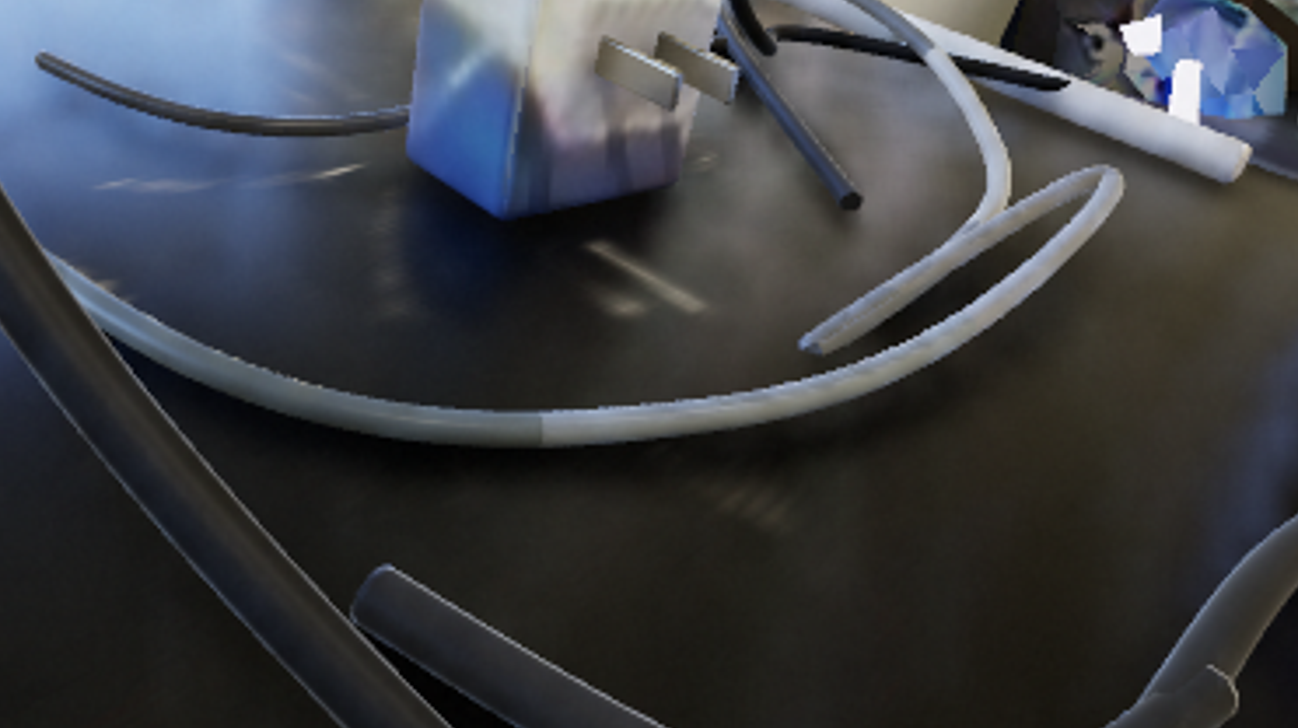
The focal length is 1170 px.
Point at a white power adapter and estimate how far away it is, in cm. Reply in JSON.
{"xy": [554, 33], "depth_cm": 17.1}
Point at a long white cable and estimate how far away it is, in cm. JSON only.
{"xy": [180, 348], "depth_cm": 13.4}
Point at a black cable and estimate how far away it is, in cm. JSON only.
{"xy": [197, 498], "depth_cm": 7.1}
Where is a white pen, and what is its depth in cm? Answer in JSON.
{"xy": [1121, 117], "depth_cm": 28.5}
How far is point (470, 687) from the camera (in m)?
0.10
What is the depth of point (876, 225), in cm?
21.6
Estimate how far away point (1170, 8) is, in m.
1.41
